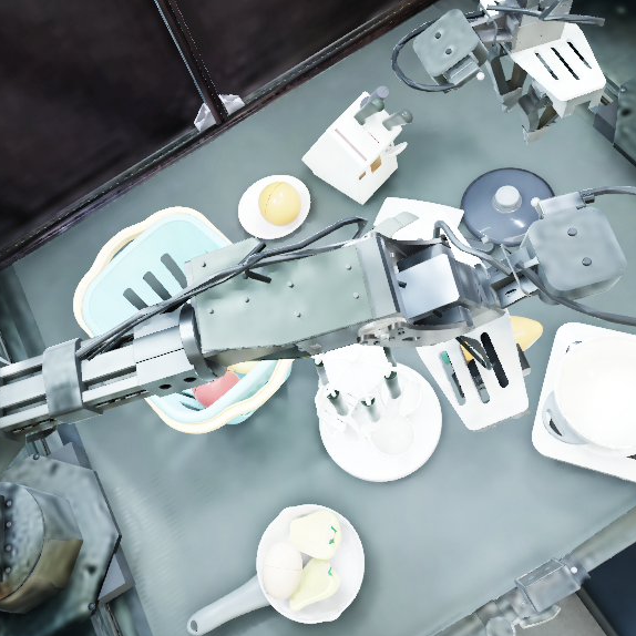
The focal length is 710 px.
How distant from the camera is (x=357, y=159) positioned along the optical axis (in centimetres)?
84.9

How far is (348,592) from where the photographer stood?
0.753m

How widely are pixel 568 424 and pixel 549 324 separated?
0.171 m

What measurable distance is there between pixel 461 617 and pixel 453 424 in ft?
0.656

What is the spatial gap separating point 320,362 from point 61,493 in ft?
1.223

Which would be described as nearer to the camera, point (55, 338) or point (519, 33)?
point (519, 33)

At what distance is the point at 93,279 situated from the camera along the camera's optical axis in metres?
0.833

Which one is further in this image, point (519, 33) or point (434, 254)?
point (519, 33)

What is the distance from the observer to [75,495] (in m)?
0.815

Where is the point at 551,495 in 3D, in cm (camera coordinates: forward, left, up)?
(76.0, -24.4, -18.7)

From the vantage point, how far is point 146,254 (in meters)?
0.853

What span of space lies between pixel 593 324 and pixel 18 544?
672 millimetres

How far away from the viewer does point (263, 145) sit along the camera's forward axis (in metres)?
1.026

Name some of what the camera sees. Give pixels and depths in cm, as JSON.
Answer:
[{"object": "toy vegetable", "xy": [322, 535], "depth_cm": 75.6}, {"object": "toy ladle", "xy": [398, 437], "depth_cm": 78.1}, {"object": "white pot", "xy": [619, 373], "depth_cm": 75.9}]

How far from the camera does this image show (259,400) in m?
0.730

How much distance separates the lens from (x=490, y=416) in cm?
45.9

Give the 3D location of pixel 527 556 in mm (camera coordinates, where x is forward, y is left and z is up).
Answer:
(740, -214, -245)

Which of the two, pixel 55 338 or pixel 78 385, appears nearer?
pixel 78 385
